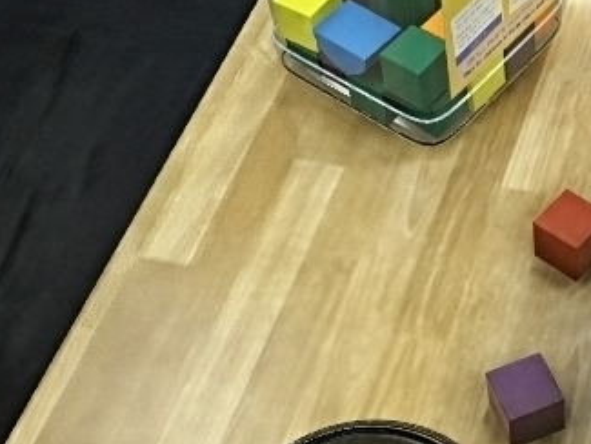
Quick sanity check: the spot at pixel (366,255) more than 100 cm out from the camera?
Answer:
Nope
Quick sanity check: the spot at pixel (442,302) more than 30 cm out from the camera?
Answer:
Yep
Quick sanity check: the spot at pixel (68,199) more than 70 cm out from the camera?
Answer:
Yep
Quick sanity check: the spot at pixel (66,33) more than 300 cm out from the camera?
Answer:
Nope
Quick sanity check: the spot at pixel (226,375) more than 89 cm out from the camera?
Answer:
Nope
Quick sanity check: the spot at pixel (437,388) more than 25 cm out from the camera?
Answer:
Yep
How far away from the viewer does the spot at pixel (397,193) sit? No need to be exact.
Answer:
About 60 cm
